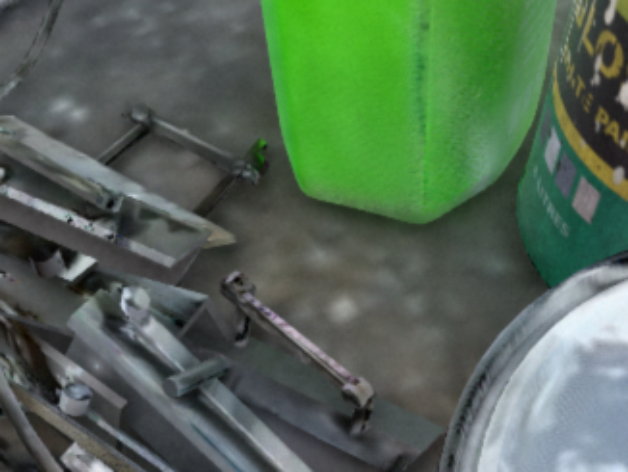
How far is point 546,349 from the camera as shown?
22.3cm

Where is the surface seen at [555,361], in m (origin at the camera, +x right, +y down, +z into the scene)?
(0.058, 0.030, 0.225)

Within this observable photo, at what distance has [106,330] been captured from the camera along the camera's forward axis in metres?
0.361

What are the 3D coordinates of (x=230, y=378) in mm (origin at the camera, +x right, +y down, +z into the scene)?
(-37, 64, 422)

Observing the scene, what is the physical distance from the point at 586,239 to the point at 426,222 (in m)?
0.088

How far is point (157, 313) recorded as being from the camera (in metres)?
0.396

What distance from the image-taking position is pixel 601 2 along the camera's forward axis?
0.358m

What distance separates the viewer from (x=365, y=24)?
1.267 feet

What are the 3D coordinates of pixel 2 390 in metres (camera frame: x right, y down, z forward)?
(-0.117, 0.058, 0.357)

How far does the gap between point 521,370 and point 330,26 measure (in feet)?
0.703

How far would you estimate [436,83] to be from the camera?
0.399m

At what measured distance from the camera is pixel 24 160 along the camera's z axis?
0.454 m

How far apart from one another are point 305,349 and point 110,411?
83 mm

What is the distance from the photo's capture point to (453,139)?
43.4cm

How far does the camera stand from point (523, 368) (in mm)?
220
